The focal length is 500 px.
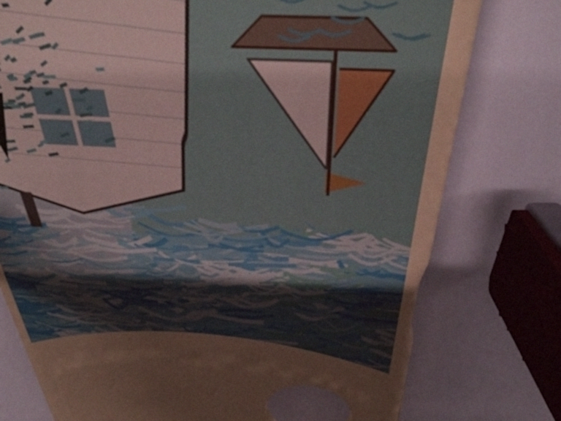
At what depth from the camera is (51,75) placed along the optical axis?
0.071 metres

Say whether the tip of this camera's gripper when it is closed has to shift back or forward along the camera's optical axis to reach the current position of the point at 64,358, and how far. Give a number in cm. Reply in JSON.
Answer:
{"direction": "forward", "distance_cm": 2.4}

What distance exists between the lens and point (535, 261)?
0.069 m

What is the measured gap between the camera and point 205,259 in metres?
0.086

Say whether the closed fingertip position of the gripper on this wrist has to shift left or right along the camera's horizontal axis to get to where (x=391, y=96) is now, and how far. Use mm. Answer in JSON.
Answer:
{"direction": "right", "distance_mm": 23}

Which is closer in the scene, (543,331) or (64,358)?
(543,331)

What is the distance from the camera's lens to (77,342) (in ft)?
0.336

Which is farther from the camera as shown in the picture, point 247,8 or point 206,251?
point 206,251

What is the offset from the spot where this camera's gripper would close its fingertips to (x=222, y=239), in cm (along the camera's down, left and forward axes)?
(-0.2, 0.1, 0.3)

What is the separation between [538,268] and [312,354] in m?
0.045

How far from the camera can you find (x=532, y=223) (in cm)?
7.3

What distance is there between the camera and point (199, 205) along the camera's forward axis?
8.0 cm

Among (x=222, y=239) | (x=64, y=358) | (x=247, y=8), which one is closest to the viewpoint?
(x=247, y=8)

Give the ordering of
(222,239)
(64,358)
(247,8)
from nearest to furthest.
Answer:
1. (247,8)
2. (222,239)
3. (64,358)

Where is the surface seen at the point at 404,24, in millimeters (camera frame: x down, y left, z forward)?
(-23, -15, 62)

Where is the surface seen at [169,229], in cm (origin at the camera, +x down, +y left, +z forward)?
(0.3, 1.8, 8.4)

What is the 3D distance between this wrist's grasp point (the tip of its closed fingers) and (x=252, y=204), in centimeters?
0.9

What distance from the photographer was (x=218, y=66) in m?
0.068

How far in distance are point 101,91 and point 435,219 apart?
5.4 centimetres

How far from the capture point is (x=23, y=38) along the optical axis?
2.70 inches

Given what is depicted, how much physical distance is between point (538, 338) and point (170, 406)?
7.6 centimetres

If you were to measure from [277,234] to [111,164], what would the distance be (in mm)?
28

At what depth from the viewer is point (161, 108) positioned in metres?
0.072

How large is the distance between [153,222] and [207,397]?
0.145ft

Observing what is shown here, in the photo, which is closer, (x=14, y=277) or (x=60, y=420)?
(x=14, y=277)

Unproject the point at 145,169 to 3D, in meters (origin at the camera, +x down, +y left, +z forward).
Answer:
(-0.006, 0.021, 0.078)
